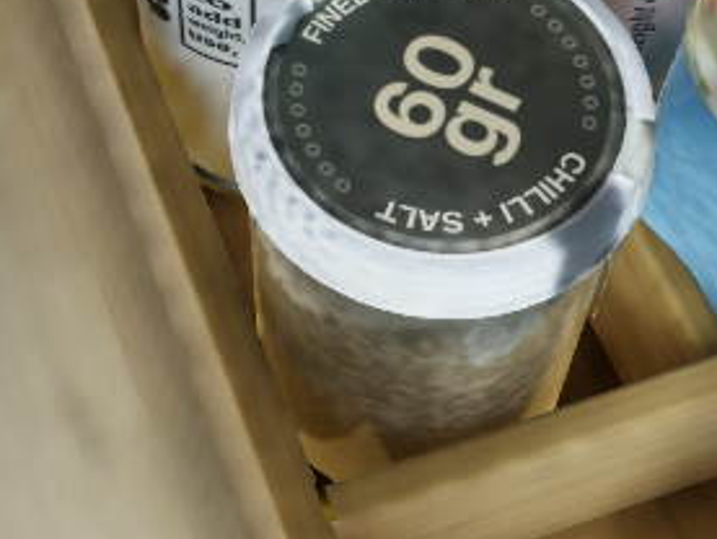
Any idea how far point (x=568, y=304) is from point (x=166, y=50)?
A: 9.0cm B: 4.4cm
A: 9.0cm

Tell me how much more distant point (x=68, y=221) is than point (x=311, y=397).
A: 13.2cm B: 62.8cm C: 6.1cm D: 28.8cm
C: 6.1cm

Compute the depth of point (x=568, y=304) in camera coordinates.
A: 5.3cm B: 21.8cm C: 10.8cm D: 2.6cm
B: 21.8cm

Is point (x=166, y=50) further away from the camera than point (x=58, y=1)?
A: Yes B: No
B: No

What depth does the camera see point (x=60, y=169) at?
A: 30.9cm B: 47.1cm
A: 30.9cm

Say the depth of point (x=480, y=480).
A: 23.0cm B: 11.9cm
A: 23.0cm

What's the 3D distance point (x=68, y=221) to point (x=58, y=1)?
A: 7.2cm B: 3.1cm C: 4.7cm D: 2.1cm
C: 4.7cm

